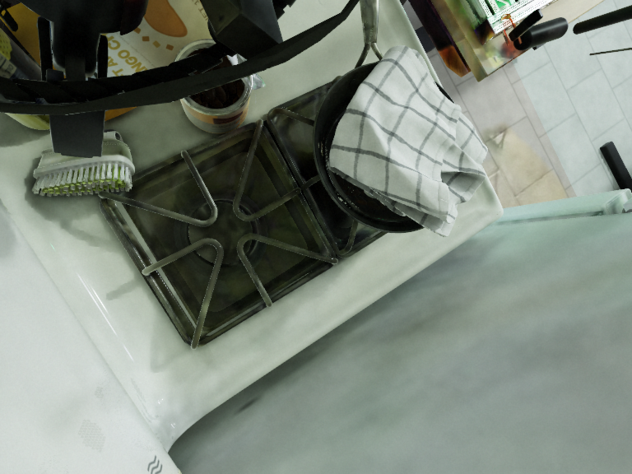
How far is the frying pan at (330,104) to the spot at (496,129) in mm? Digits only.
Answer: 1569
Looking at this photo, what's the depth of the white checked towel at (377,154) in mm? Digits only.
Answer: 339
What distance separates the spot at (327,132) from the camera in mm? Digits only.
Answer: 402
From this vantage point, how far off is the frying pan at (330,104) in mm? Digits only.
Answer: 394
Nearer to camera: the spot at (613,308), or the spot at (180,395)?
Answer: spot at (613,308)
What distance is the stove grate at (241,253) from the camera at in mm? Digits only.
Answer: 390
